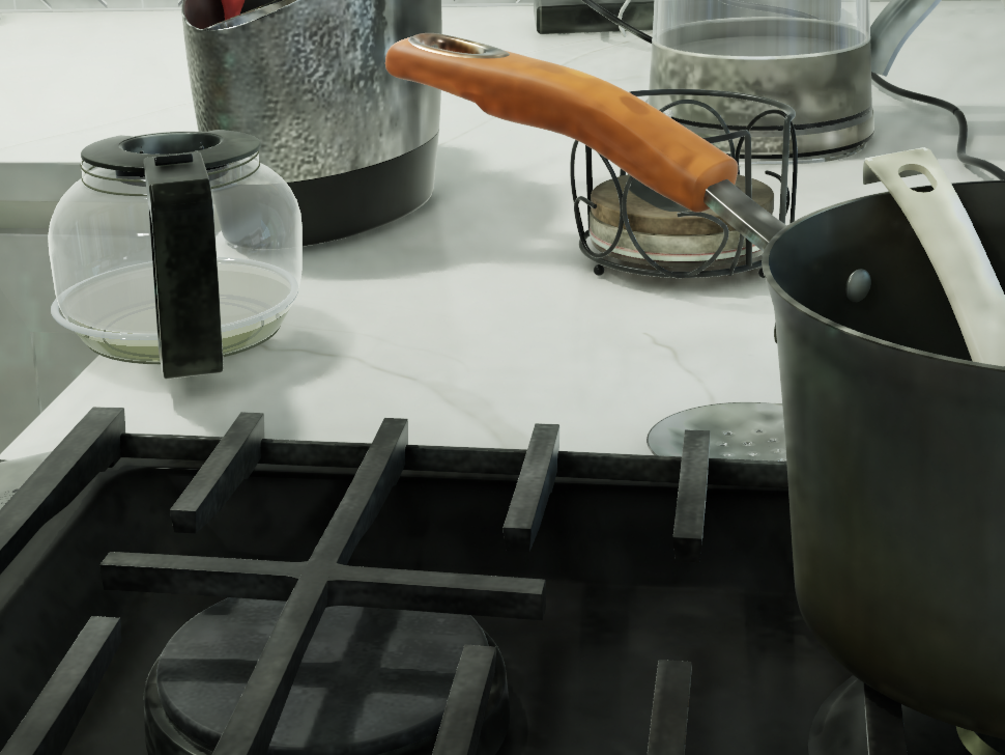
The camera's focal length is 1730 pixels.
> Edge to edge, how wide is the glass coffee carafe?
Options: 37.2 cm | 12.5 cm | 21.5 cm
12.5 cm
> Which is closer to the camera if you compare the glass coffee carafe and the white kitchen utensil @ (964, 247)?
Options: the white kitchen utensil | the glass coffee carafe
the white kitchen utensil
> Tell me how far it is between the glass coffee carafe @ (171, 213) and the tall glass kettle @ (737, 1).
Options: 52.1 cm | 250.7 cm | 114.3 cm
52.1 cm
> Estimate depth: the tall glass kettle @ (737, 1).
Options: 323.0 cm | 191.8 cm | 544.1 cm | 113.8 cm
113.8 cm
